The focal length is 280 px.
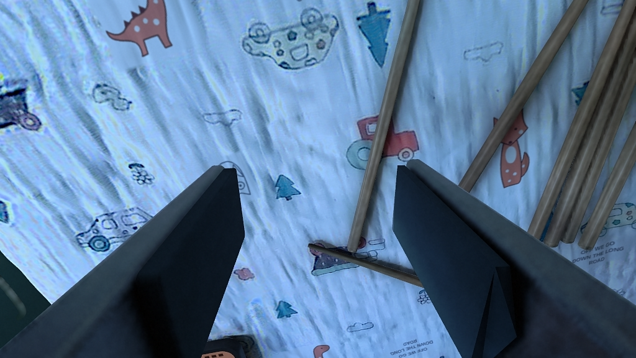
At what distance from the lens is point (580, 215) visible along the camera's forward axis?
195 millimetres

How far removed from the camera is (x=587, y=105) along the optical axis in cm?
16.9

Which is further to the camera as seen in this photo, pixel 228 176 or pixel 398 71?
pixel 398 71

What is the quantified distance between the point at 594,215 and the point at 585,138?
61mm

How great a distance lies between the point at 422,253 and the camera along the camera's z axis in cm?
6.1

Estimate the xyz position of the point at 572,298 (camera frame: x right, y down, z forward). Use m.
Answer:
(0.027, 0.013, 0.030)

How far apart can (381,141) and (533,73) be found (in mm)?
95

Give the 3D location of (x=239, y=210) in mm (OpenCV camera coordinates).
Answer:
(-22, 9, 77)

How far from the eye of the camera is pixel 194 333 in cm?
4.5

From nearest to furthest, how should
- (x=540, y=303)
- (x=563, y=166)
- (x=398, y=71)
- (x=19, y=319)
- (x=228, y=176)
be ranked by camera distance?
(x=540, y=303) < (x=228, y=176) < (x=398, y=71) < (x=563, y=166) < (x=19, y=319)

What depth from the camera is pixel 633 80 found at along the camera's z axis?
0.164m

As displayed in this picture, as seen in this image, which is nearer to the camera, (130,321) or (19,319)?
(130,321)

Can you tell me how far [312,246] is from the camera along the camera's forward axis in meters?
0.196

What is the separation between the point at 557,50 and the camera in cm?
15.7

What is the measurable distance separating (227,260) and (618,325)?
0.204 feet

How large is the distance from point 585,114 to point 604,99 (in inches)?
0.51

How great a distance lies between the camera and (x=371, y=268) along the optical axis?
0.669ft
